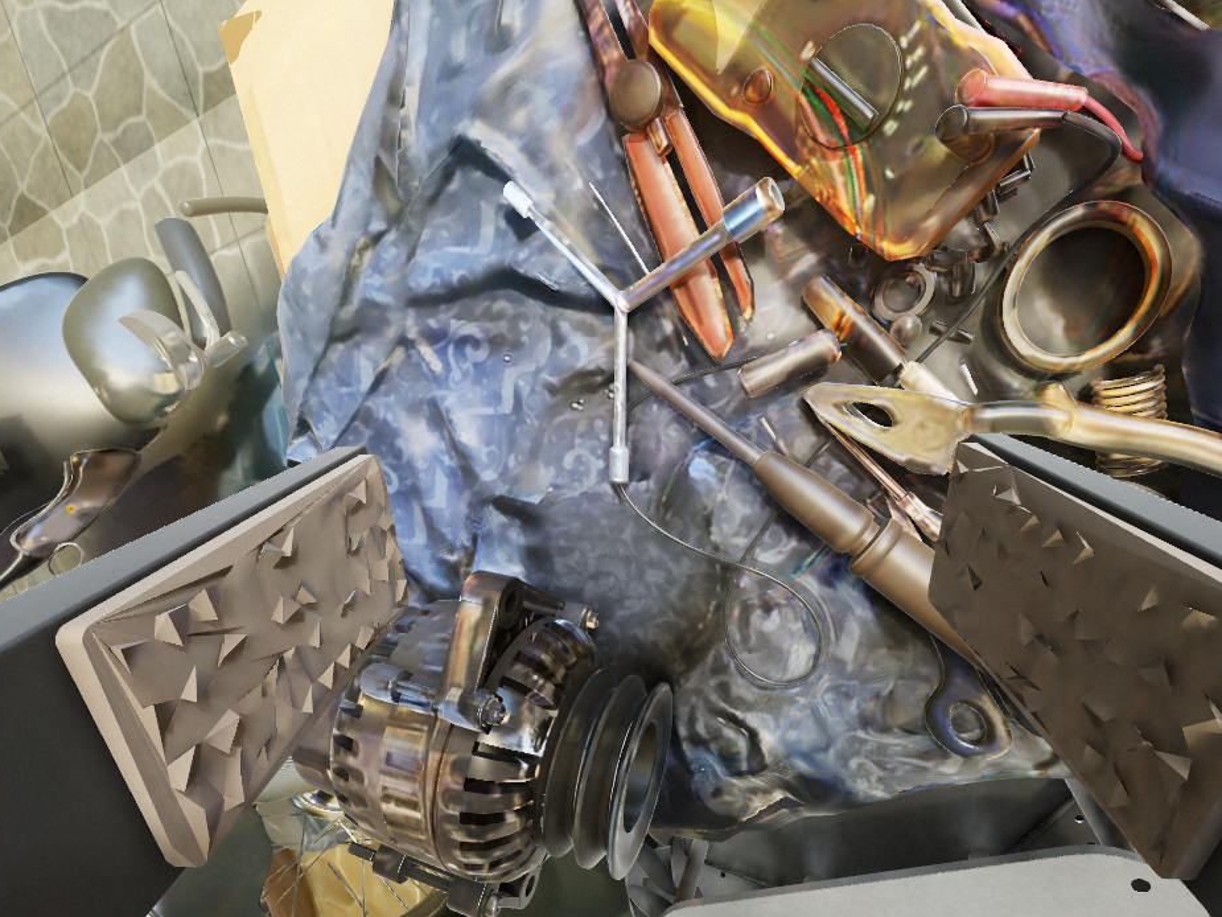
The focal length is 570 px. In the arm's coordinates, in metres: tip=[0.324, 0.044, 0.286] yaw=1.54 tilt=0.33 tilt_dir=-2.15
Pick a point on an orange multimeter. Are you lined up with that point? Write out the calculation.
Orange multimeter: at (744, 16)
Spot straight below the gripper: (786, 428)
Error right in the image ≈ -0.020 m
Error up in the image ≈ 0.161 m
Image right, in the arm's axes = (cos(yaw), sin(yaw)) = (cos(1.54), sin(1.54)) = (0.031, 1.000)
Image up, in the arm's axes = (-sin(yaw), cos(yaw)) = (-1.000, 0.031)
Move = error right * image right + error up * image up = -0.020 * (0.031, 1.000) + 0.161 * (-1.000, 0.031) = (-0.162, -0.015) m
New position = tip + move = (0.324, 0.044) + (-0.162, -0.015) = (0.162, 0.029) m
Length of the move = sqrt((-0.162)^2 + (-0.015)^2) = 0.163 m
Lined up (within 0.02 m)? 0.163 >= 0.02, so no
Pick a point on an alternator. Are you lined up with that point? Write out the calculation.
Alternator: at (535, 753)
Spot straight below the gripper: (786, 428)
Error right in the image ≈ -0.095 m
Error up in the image ≈ -0.135 m
Image right, in the arm's axes = (cos(yaw), sin(yaw)) = (cos(1.54), sin(1.54)) = (0.031, 1.000)
Image up, in the arm's axes = (-sin(yaw), cos(yaw)) = (-1.000, 0.031)
Move = error right * image right + error up * image up = -0.095 * (0.031, 1.000) + (-0.135) * (-1.000, 0.031) = (0.132, -0.099) m
New position = tip + move = (0.324, 0.044) + (0.132, -0.099) = (0.456, -0.055) m
Length of the move = sqrt(0.132^2 + (-0.099)^2) = 0.165 m
Lined up (within 0.02 m)? 0.165 >= 0.02, so no
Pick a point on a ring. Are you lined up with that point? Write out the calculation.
Ring: at (1120, 212)
Spot straight below the gripper: (786, 428)
Error right in the image ≈ 0.121 m
Error up in the image ≈ 0.081 m
Image right, in the arm's axes = (cos(yaw), sin(yaw)) = (cos(1.54), sin(1.54)) = (0.031, 1.000)
Image up, in the arm's axes = (-sin(yaw), cos(yaw)) = (-1.000, 0.031)
Move = error right * image right + error up * image up = 0.121 * (0.031, 1.000) + 0.081 * (-1.000, 0.031) = (-0.077, 0.124) m
New position = tip + move = (0.324, 0.044) + (-0.077, 0.124) = (0.247, 0.168) m
Length of the move = sqrt((-0.077)^2 + 0.124^2) = 0.146 m
Lined up (within 0.02 m)? 0.146 >= 0.02, so no
